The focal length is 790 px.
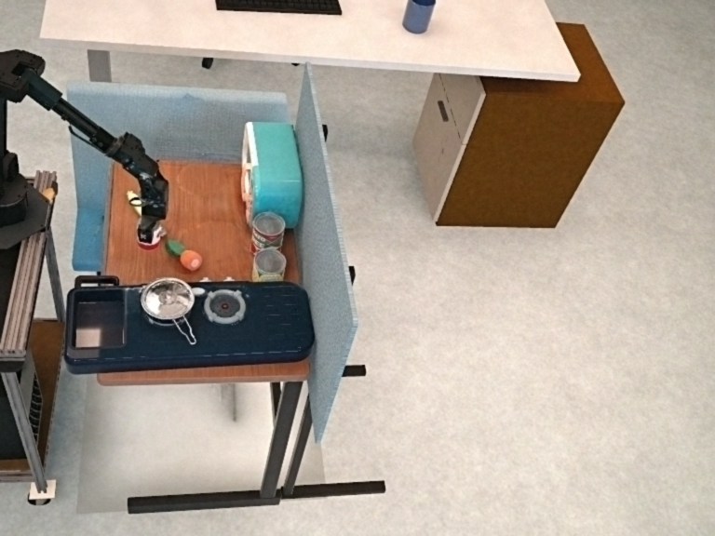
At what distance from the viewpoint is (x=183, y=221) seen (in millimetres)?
1731

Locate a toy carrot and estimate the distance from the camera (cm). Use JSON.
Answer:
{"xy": [172, 247], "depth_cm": 165.8}

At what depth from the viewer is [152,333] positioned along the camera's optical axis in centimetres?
149.0

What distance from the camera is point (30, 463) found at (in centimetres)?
178.7

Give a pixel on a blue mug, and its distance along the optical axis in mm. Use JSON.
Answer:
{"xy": [422, 12], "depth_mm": 2240}

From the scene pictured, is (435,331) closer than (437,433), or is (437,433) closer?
(437,433)

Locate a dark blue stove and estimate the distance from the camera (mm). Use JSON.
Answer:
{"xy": [256, 325], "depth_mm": 1542}

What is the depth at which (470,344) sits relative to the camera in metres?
2.530

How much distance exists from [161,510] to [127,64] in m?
1.825

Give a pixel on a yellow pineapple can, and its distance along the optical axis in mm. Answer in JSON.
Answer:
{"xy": [265, 268], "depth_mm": 1626}

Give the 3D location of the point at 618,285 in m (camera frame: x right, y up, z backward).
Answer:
(0.934, -0.062, -2.819)

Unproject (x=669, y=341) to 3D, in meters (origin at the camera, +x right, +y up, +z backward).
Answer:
(1.068, -0.250, -2.696)

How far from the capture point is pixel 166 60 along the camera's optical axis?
3142mm

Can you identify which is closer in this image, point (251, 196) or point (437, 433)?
point (251, 196)

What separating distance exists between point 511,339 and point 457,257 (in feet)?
1.186

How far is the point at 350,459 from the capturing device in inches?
86.70

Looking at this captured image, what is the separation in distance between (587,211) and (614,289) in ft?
1.241

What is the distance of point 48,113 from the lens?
2839 millimetres

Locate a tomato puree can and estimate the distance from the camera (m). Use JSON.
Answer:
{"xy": [273, 238], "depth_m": 1.653}

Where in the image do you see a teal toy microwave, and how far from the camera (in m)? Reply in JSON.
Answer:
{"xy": [269, 149], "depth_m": 1.701}

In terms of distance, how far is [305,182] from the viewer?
167.2 cm

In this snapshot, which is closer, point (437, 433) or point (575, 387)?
point (437, 433)

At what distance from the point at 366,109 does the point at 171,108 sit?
1.410 metres
